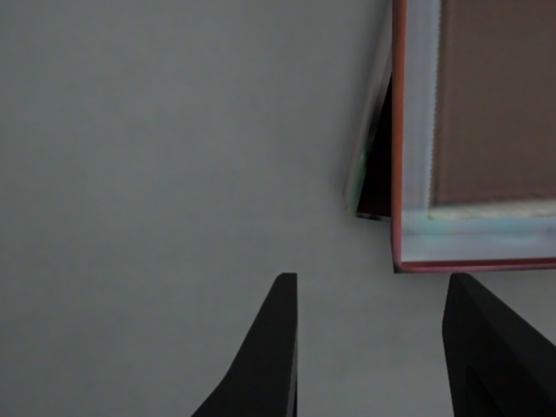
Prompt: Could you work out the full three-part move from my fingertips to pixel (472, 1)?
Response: 1.6 inches to the right, then 0.8 inches up, then 4.0 inches forward

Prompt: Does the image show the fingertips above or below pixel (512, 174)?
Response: below

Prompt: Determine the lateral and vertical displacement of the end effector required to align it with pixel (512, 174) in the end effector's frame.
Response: 2.3 inches to the right, then 1.4 inches down

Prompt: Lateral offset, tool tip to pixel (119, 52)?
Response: 2.9 inches to the left

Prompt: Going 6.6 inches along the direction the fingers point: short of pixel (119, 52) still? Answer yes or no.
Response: no

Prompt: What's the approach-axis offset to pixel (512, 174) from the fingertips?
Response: approx. 3.7 inches

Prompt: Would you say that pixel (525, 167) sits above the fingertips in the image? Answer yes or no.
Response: yes

